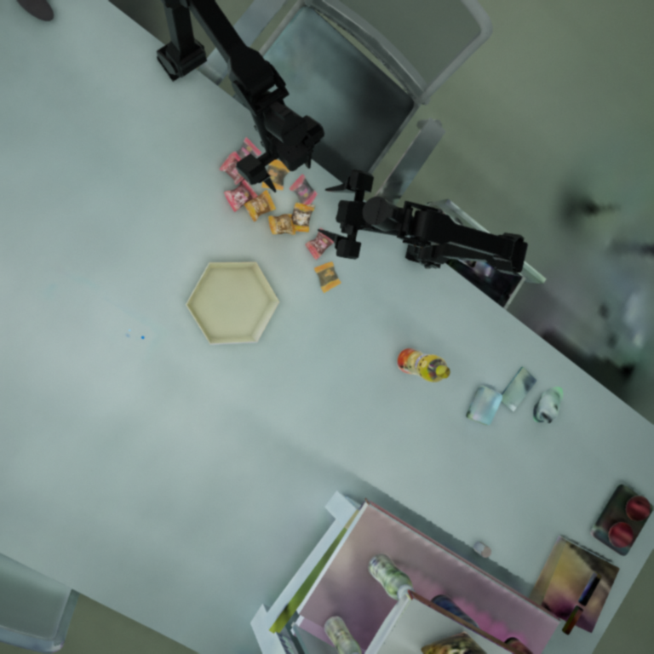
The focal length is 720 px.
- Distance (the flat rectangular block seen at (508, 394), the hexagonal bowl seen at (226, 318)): 2.7 ft
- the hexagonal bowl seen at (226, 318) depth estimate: 5.9 ft
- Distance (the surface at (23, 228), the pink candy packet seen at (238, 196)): 1.6 ft
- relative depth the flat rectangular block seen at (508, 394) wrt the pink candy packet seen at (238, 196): 1.0 ft
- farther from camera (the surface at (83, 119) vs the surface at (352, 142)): The surface at (352, 142)
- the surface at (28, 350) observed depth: 5.4 ft
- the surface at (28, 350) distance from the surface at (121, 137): 1.8 ft
